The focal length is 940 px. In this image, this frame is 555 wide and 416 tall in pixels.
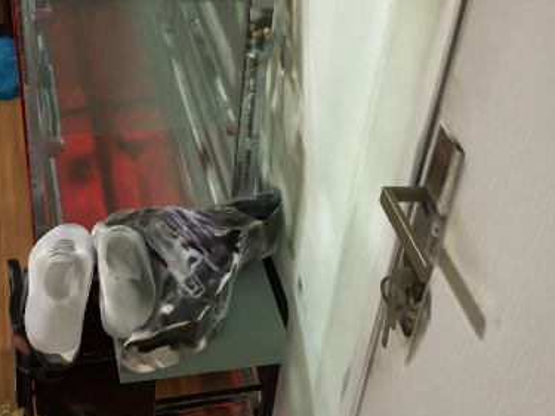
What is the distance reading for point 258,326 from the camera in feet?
5.420

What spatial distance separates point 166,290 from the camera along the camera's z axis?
160.2cm

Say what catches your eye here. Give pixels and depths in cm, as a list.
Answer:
- black bag (207, 265): 160.4 cm
- white shoe (123, 311): 153.7 cm
- dark maroon shoe box (89, 409): 168.9 cm

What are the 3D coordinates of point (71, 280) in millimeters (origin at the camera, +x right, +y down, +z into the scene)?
(-349, 123, 1598)

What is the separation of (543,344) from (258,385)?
1050 millimetres

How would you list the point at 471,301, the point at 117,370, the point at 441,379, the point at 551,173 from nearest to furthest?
the point at 551,173, the point at 471,301, the point at 441,379, the point at 117,370

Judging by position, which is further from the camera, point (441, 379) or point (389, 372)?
point (389, 372)

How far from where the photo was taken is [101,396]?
1673 millimetres

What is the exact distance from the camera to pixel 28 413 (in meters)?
1.698

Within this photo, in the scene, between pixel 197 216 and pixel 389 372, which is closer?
pixel 389 372

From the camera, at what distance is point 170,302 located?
5.178ft

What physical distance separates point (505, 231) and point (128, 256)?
0.828 meters

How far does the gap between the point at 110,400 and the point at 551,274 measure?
1.044 m

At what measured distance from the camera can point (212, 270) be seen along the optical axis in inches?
63.00

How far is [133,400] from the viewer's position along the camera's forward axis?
1.704m

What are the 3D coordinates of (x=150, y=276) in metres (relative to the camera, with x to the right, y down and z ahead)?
(-0.218, 0.117, 1.608)

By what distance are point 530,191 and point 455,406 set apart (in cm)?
31.6

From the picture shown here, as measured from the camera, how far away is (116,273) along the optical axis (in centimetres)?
158.8
